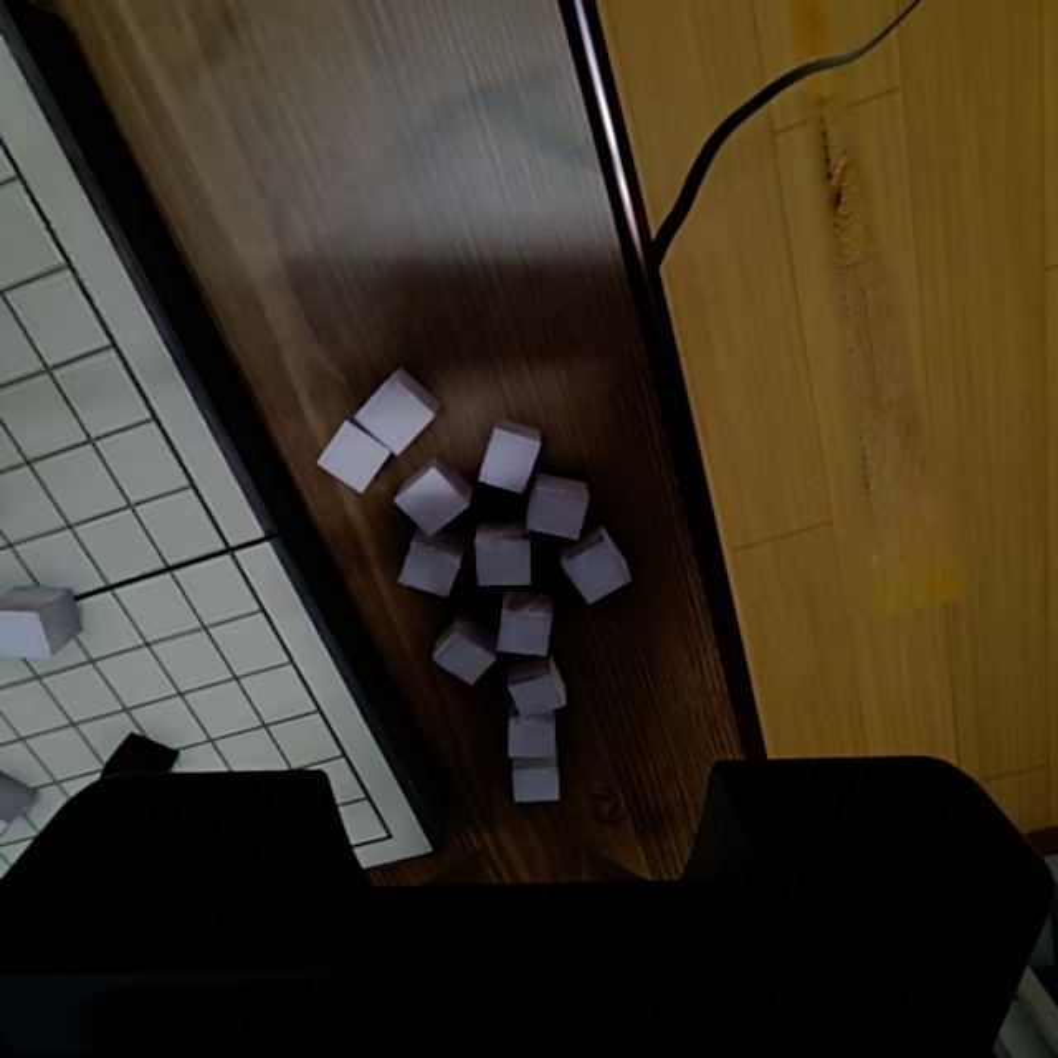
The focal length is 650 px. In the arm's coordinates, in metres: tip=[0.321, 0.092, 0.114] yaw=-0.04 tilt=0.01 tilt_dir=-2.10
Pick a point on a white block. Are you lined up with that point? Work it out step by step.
White block: pixel (432, 498)
Going straight down, the gripper lands at: (534, 800)
Error right in the picture ~ -0.018 m
Error up in the picture ~ 0.084 m
Picture right, in the arm's axes = (cos(yaw), sin(yaw)) = (cos(-0.04), sin(-0.04)) = (0.999, -0.040)
Picture up, in the arm's axes = (-sin(yaw), cos(yaw)) = (0.040, 0.999)
Move = error right * picture right + error up * picture up = -0.018 * (0.999, -0.040) + 0.084 * (0.040, 0.999) = (-0.015, 0.085) m
Target = tip + move = (0.321, 0.092) + (-0.015, 0.085) = (0.306, 0.177) m
Length of the move = sqrt((-0.015)**2 + 0.085**2) = 0.086 m
Lined up (within 0.02 m)? 0.086 >= 0.02, so no
